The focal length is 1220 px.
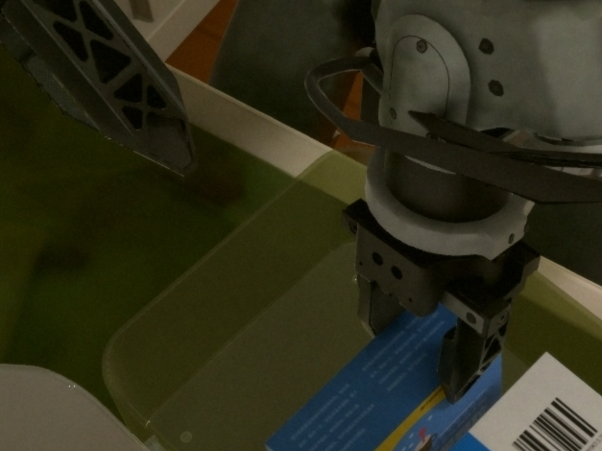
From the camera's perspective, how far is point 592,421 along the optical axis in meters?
0.520

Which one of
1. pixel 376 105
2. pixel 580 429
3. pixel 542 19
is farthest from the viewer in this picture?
pixel 580 429

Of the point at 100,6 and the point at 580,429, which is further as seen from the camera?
the point at 580,429

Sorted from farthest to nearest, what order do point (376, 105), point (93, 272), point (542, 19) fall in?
point (93, 272)
point (376, 105)
point (542, 19)

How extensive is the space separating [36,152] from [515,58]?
40.1cm

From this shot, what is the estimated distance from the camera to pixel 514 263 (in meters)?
0.470

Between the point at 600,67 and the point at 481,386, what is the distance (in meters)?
0.233

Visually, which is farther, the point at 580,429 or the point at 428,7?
the point at 580,429

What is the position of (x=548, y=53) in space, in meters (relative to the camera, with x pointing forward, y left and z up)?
(0.355, -0.072, 0.050)

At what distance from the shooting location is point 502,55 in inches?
14.75

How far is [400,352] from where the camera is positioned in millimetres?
526

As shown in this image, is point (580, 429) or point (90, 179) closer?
point (580, 429)

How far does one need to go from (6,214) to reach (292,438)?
25.7 cm

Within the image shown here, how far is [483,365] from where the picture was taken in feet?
1.617

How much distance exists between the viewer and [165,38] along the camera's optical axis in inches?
66.24

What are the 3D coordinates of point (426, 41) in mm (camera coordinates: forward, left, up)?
(390, -40, 59)

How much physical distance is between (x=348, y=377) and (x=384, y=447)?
0.115 feet

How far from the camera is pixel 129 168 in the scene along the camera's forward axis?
2.286 ft

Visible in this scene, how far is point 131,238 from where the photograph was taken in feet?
2.204

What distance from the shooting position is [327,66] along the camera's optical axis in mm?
432

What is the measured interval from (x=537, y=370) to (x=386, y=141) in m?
0.185

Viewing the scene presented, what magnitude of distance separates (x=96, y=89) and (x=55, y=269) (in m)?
0.302

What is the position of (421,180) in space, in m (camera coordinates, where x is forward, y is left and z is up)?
(0.432, -0.043, 0.016)
